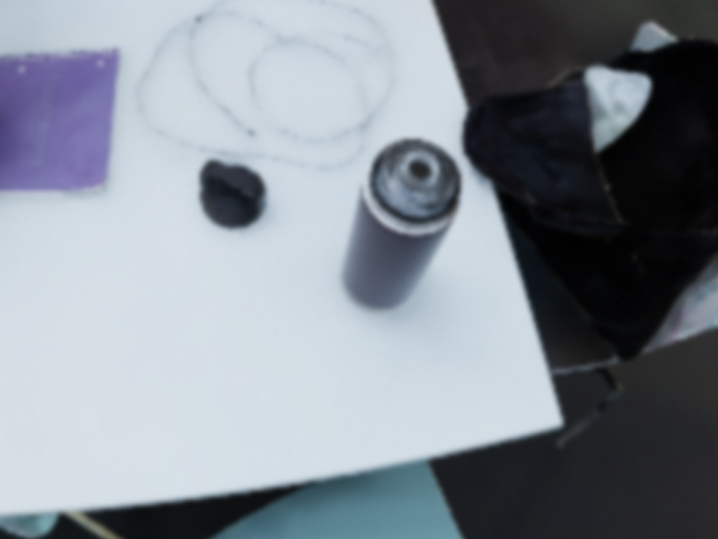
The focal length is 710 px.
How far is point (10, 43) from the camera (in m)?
0.851
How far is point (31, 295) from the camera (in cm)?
70.0
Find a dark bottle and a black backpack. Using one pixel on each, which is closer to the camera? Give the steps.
Dark bottle: at (374, 255), depth ≈ 63.3 cm
Black backpack: at (716, 107), depth ≈ 89.6 cm
Comparison: 63.3 < 89.6
Closer: dark bottle
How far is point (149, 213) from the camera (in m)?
0.768
